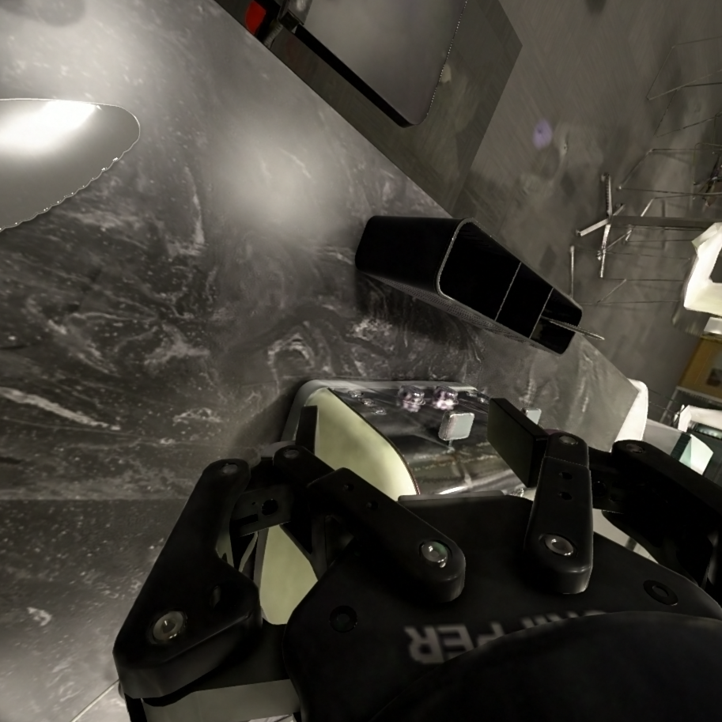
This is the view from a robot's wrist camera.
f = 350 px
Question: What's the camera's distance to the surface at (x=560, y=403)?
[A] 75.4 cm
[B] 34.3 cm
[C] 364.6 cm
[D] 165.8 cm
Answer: [A] 75.4 cm

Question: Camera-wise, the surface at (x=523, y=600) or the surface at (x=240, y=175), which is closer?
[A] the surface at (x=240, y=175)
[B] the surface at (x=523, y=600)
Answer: [B] the surface at (x=523, y=600)

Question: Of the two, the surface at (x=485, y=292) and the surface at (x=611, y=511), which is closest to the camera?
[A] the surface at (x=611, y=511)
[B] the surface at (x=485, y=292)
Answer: [A] the surface at (x=611, y=511)

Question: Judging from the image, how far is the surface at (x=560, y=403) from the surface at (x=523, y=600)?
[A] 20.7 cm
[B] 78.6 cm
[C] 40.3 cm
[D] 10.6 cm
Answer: [B] 78.6 cm

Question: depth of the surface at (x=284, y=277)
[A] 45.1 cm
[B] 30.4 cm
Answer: [B] 30.4 cm

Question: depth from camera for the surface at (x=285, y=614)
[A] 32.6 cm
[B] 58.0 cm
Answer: [A] 32.6 cm

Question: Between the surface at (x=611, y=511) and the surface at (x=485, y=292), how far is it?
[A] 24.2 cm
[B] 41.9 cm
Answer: [A] 24.2 cm

